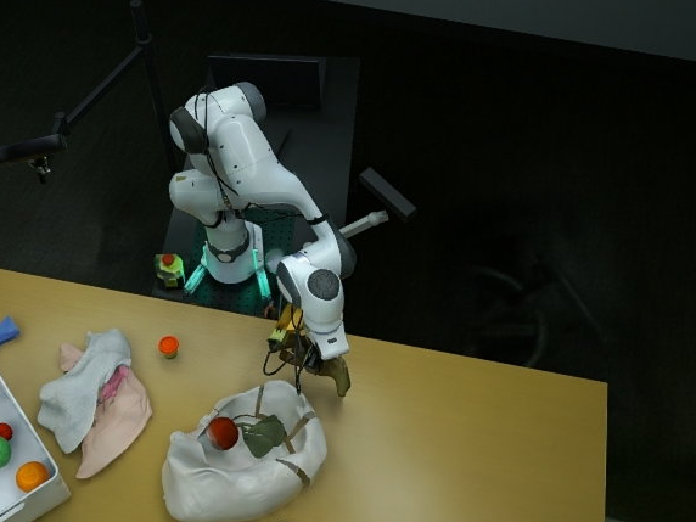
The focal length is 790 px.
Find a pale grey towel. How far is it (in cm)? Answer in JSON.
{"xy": [77, 386], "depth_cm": 192.4}
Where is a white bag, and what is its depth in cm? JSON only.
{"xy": [202, 495], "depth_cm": 174.2}
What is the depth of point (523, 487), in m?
1.860
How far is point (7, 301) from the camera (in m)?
2.196
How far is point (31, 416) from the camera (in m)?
1.992
